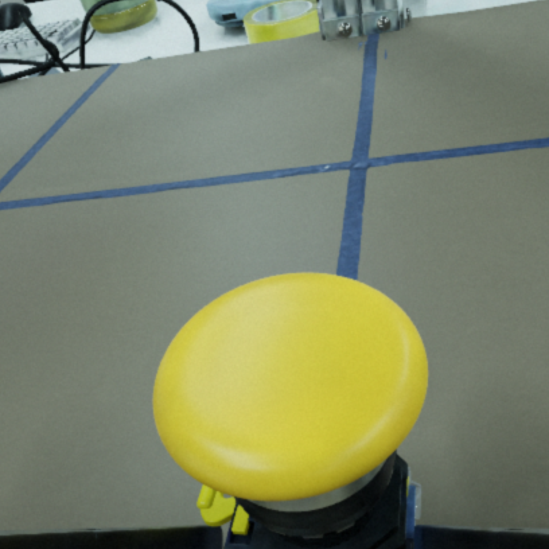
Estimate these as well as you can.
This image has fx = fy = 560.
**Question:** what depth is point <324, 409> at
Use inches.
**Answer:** 2.7 inches

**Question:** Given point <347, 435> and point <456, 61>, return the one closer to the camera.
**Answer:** Point <347, 435>

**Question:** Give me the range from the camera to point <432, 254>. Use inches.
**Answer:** 9.6 inches

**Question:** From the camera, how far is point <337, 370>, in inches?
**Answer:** 2.8 inches

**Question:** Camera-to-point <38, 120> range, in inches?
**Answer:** 19.4 inches

